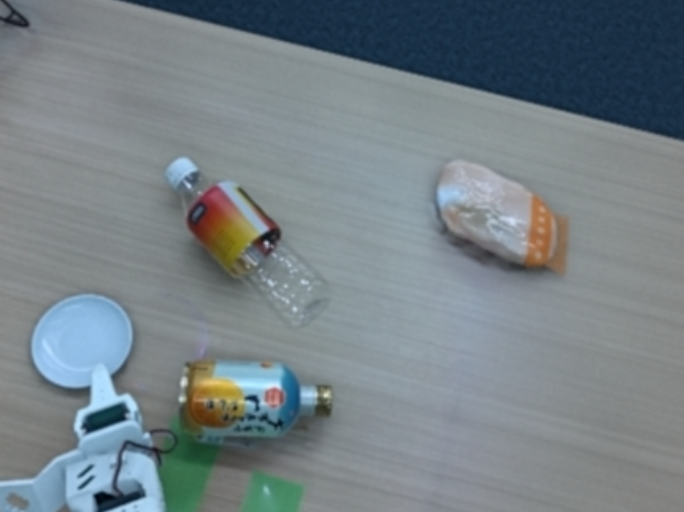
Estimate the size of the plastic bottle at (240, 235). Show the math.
True size ≈ 19.6 cm
Edges: (182, 177), (320, 315)
Apparent size = √((320 - 182)² + (315 - 177)²) = 195 px
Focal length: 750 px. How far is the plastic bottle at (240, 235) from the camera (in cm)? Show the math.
Distance from the camera = focal length · true size / apparent size = 750 · 19.6 / 195 = 75.4 cm
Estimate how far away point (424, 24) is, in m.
1.896
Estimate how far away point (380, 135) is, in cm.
86.4
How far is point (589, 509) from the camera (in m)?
0.690
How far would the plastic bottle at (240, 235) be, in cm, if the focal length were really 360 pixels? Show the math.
Distance from the camera = focal length · true size / apparent size = 360 · 19.6 / 195 = 36.2 cm
